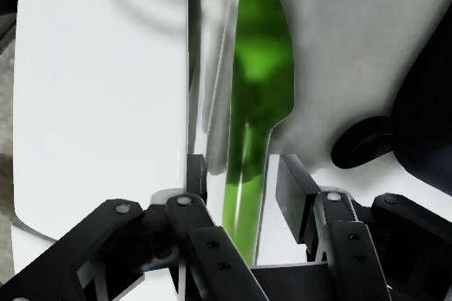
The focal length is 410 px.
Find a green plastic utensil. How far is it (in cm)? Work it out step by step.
Location: (271, 66)
Endpoints: (230, 106), (292, 111)
Size in the image = √((292 − 230)² + (111 − 106)²) = 62 px
Physical size ≈ 2.5 cm
Depth = focal length × physical size / size in the image = 410 × 2.5 / 62 = 16.5 cm
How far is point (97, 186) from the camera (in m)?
0.213
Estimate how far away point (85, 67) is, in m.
0.204
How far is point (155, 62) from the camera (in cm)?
18.3
